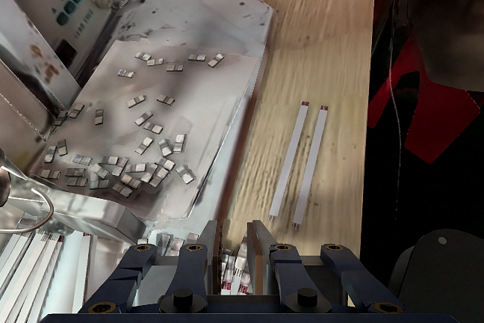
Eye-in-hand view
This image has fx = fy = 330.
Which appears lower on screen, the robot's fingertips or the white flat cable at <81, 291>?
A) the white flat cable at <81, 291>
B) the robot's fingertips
A
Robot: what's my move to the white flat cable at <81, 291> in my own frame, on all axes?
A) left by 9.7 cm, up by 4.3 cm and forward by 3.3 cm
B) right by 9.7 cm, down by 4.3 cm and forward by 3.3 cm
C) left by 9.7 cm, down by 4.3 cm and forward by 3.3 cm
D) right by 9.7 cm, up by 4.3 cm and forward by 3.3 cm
C
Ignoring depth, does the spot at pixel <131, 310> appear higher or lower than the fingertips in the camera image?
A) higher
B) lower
B
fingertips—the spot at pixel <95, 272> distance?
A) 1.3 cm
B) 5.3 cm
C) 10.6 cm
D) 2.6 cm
C
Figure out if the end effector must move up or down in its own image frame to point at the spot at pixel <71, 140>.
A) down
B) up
B
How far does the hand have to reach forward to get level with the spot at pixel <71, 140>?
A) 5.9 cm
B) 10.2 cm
B
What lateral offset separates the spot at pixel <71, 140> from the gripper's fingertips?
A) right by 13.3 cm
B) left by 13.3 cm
B
